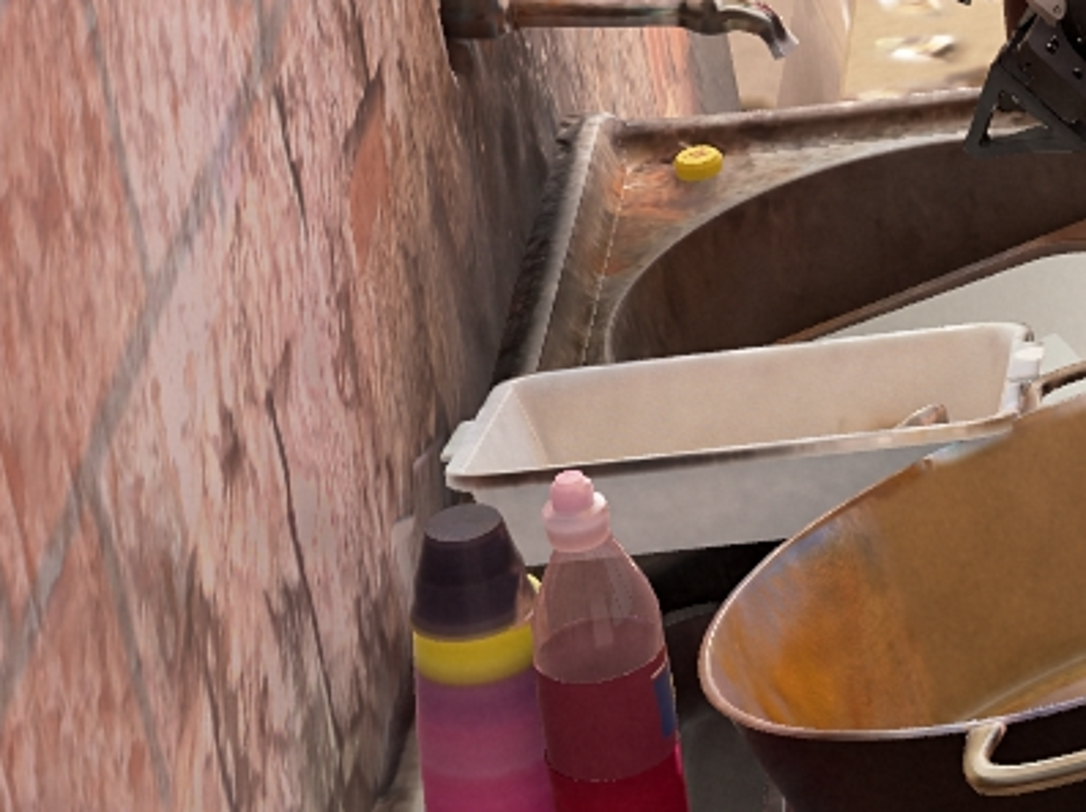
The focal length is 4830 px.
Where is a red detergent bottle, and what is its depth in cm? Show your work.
Location: (616, 630)
Edges: (547, 768), (681, 747)
Apparent size = √((681 - 547)² + (768 - 747)²) = 136 px
Physical size ≈ 6.3 cm
Depth = focal length · physical size / apparent size = 4830 · 6.3 / 136 = 223.7 cm
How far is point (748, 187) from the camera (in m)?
3.084
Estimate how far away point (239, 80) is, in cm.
228.1
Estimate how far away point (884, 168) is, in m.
3.103
